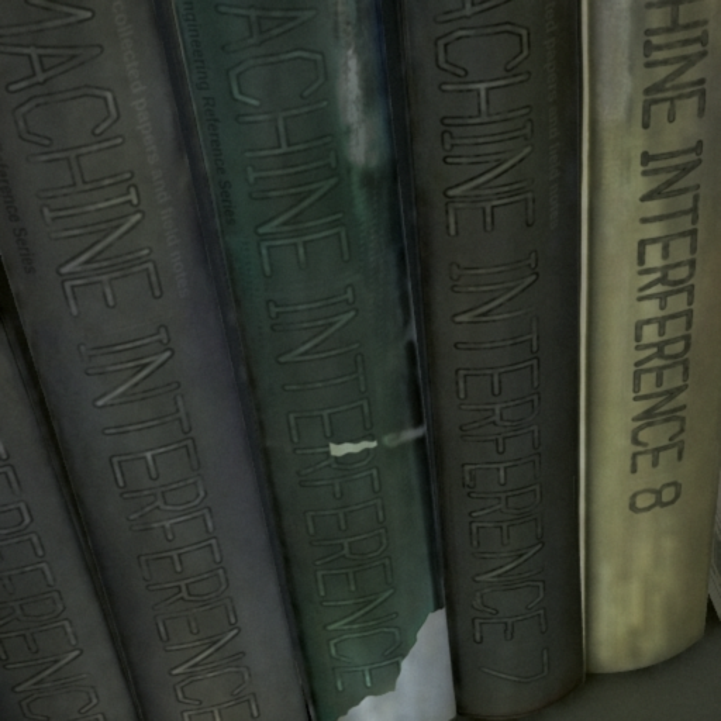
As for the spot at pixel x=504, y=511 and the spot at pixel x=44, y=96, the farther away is the spot at pixel x=504, y=511.
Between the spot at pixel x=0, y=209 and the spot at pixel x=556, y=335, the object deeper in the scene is the spot at pixel x=556, y=335.
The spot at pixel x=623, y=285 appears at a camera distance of 38 cm.
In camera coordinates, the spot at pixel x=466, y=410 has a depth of 39 cm.
